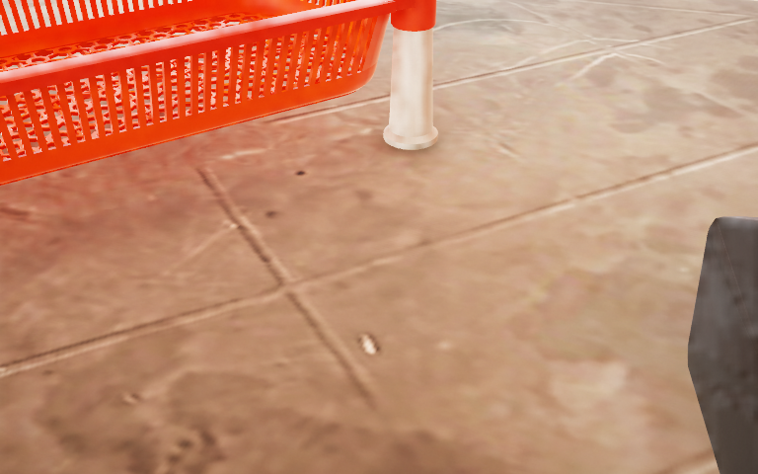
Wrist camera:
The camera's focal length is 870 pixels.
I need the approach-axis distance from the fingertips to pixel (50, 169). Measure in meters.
0.334 meters
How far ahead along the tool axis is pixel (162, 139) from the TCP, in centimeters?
36.4 centimeters
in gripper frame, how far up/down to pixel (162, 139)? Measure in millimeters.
Down by 109 millimeters
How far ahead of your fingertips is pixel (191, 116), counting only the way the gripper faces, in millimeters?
369 millimeters
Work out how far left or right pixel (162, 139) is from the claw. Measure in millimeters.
Left by 103 millimeters
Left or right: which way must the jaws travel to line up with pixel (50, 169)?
Left
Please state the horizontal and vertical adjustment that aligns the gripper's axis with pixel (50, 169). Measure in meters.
Left by 0.151 meters, down by 0.114 meters
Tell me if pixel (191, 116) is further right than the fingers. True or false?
False
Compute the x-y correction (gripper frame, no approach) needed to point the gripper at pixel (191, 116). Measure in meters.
Left by 0.087 meters, down by 0.098 meters
